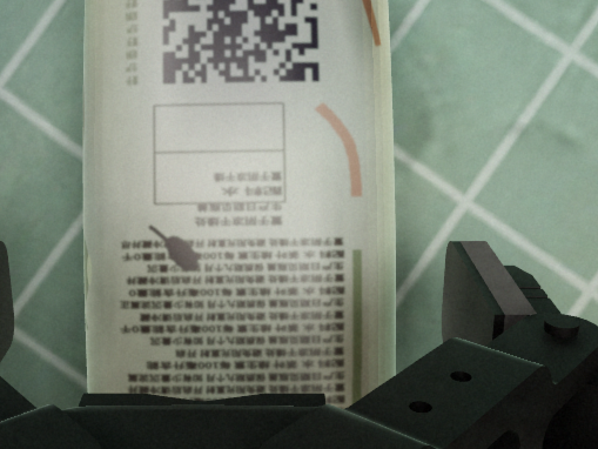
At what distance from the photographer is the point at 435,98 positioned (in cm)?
22.5

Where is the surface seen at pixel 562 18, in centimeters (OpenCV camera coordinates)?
(6.8, -5.3, 22.6)

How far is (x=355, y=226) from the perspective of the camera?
0.166 meters

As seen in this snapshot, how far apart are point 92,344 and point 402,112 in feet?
0.334

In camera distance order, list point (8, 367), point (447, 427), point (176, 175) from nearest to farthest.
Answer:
point (447, 427) → point (176, 175) → point (8, 367)

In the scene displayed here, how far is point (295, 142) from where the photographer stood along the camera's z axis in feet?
0.538

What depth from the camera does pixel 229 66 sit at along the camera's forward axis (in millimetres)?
164

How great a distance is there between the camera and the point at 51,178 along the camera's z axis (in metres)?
0.223

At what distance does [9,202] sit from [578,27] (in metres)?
0.154

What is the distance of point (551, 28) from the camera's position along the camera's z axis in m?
0.226

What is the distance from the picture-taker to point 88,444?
82 millimetres

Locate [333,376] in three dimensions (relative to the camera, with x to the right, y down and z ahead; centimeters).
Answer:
(0.6, 2.9, 16.4)

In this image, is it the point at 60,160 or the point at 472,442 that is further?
the point at 60,160

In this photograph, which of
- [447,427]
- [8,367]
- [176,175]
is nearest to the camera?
[447,427]

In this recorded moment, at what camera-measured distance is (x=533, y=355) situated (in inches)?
4.64

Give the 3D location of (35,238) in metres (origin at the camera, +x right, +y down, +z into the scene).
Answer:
(-0.068, 0.003, 0.223)

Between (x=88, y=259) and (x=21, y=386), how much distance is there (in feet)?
0.223

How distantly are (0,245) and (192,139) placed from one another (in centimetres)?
4.1

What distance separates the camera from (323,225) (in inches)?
6.46

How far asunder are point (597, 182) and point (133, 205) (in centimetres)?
12.3

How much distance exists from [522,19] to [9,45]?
0.134 metres

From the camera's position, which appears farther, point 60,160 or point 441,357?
point 60,160

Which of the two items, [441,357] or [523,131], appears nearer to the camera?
[441,357]
